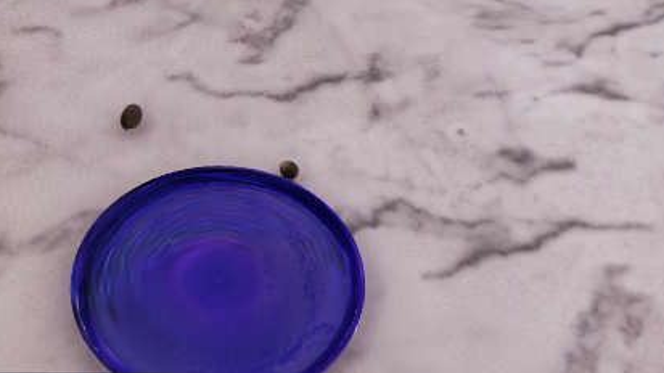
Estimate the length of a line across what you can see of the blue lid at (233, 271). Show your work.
True size: about 9.0 cm
Opposite edges: (72, 265), (364, 276)
Size in the image = sqrt((364 - 72)^2 + (276 - 265)^2) = 292 px
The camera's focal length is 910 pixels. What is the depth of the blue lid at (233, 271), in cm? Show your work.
Distance from the camera = focal length * true size / size in the image = 910 * 9.0 / 292 = 28.0 cm
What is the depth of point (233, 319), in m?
0.268
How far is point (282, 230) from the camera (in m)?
0.285
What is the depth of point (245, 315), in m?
0.268
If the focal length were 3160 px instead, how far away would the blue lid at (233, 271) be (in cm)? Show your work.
Distance from the camera = focal length * true size / size in the image = 3160 * 9.0 / 292 = 97.4 cm
